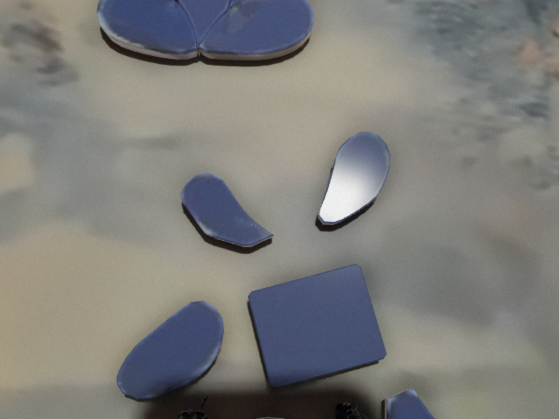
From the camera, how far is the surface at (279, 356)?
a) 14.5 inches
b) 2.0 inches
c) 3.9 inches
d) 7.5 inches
c) 3.9 inches
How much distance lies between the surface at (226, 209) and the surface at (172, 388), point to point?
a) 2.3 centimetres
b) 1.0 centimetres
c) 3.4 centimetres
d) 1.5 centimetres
c) 3.4 centimetres
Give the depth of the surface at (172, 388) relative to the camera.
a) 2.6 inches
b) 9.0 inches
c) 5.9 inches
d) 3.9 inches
d) 3.9 inches
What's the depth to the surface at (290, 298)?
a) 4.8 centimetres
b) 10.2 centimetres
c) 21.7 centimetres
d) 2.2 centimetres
b) 10.2 centimetres
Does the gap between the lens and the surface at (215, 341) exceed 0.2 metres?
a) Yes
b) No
b) No
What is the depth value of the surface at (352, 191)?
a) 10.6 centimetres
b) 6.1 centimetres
a) 10.6 centimetres
